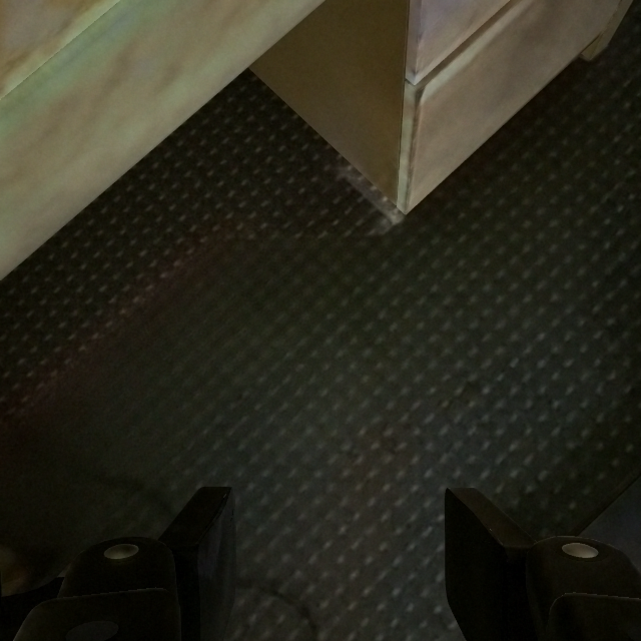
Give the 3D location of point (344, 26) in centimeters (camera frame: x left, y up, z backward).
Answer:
(-2.2, 27.8, -54.5)

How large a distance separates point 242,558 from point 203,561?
0.760 meters

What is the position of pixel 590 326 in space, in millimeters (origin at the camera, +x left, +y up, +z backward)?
(-374, -8, -799)

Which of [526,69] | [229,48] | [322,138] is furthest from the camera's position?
[322,138]

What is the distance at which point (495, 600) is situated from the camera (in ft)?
0.256

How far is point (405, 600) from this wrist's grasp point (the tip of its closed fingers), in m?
0.715

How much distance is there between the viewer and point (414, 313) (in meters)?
0.829

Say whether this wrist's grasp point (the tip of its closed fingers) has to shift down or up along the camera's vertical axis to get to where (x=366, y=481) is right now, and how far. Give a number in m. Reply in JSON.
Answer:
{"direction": "down", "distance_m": 0.176}

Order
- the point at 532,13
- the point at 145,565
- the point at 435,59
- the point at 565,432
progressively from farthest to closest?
the point at 565,432
the point at 532,13
the point at 435,59
the point at 145,565

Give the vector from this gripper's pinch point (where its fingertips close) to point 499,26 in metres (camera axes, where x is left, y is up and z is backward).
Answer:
(-0.165, 0.321, -0.431)

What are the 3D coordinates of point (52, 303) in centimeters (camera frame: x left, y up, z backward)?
(41.3, 2.5, -89.0)

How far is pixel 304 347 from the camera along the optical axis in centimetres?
83.4

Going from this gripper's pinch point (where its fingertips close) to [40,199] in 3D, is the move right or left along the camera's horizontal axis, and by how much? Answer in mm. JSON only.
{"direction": "left", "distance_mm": 43}

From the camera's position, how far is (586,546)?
6.8 cm

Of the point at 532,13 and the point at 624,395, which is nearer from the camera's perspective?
the point at 532,13

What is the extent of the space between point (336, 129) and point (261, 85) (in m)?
0.245

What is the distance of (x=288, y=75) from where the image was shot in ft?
2.487

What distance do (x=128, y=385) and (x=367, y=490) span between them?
37.7 centimetres

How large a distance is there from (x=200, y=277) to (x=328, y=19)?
43.2 centimetres

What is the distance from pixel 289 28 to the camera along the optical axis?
0.093m

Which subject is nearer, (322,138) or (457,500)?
(457,500)

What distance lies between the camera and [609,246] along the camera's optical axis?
82.2 cm

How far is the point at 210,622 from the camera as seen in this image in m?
0.082

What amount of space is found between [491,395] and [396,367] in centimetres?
13.5

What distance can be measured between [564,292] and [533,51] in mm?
324

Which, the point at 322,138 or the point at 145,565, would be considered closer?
the point at 145,565

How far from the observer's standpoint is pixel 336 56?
606 millimetres
